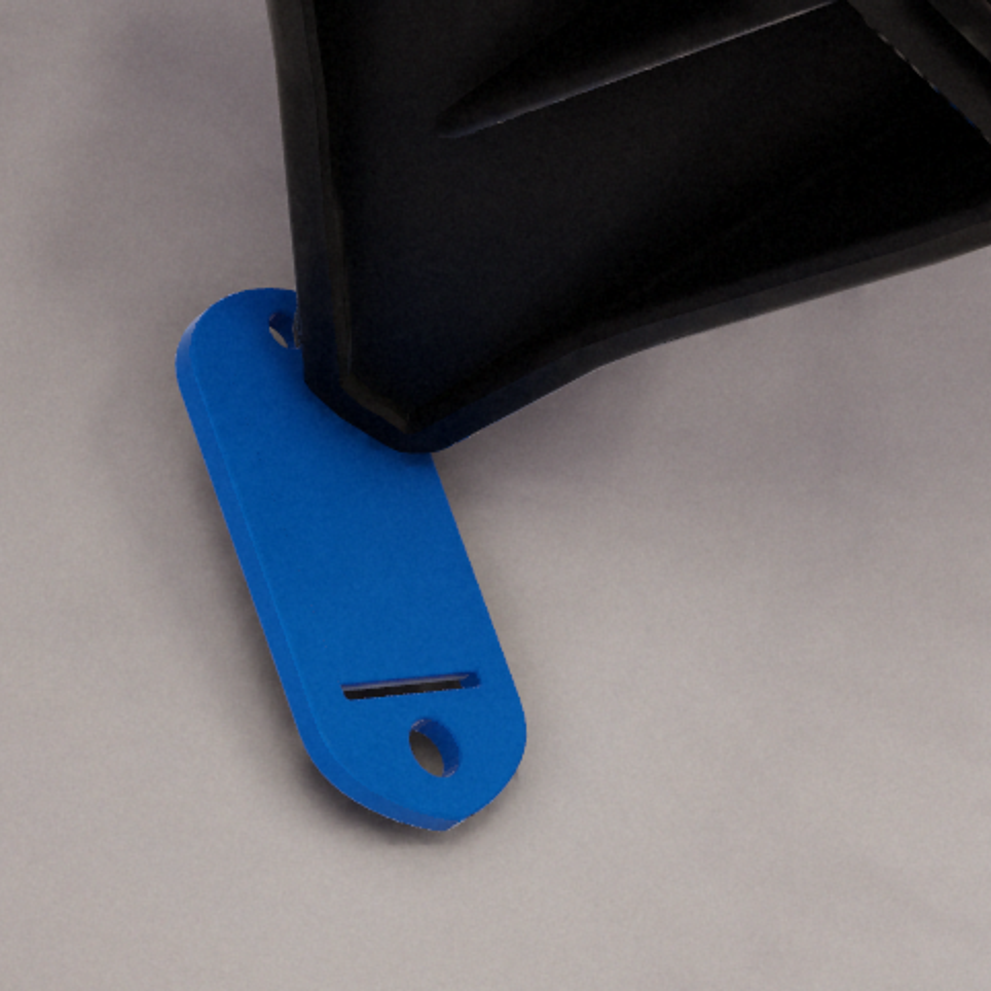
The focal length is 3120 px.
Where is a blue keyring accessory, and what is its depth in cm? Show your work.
Position in the image: (336, 506)
Edge pixels: (254, 290), (450, 828)
Size in the image = √((450 - 254)² + (828 - 290)²) = 573 px
True size ≈ 5.0 cm
Depth = focal length × true size / size in the image = 3120 × 5.0 / 573 = 27.2 cm
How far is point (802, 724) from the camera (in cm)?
27.8
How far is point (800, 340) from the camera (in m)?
0.310
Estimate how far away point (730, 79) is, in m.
0.235
